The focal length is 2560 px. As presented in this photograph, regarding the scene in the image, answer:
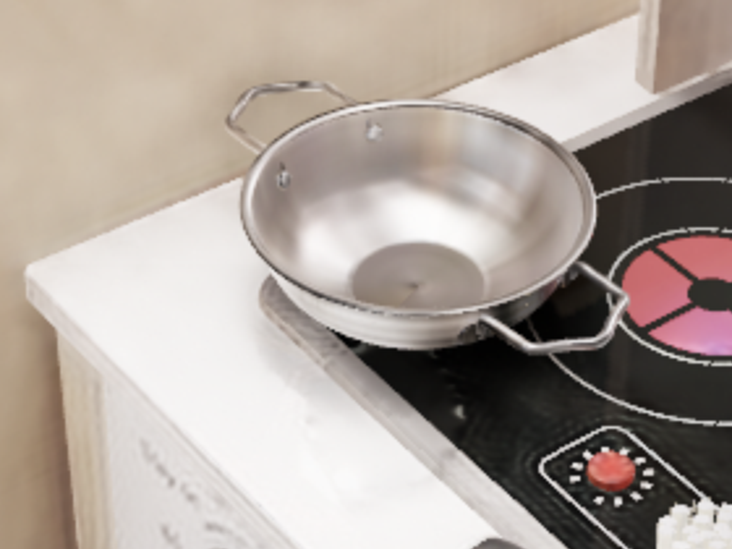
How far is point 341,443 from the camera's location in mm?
671

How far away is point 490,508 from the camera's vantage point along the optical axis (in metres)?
0.647

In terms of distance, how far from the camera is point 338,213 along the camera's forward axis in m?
0.729

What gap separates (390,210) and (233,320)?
5.8cm

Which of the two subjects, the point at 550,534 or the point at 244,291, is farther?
the point at 244,291

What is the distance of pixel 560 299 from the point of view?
0.710 metres

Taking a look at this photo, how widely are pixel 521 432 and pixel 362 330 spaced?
1.94 inches

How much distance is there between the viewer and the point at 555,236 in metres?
0.711

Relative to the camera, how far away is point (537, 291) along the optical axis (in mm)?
673

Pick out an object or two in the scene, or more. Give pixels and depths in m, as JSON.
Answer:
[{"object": "silver metal pan", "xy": [390, 239], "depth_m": 0.728}]

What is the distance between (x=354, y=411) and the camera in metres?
0.680

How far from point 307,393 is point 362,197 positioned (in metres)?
0.073

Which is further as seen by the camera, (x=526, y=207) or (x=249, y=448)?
(x=526, y=207)

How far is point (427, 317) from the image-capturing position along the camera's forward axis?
66.2 centimetres

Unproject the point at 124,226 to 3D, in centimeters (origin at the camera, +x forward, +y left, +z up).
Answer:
(74.2, 7.0, 1.4)

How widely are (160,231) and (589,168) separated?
0.128 meters

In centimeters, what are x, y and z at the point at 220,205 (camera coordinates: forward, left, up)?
(74.9, 4.2, 2.0)

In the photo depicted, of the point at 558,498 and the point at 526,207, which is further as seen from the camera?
the point at 526,207
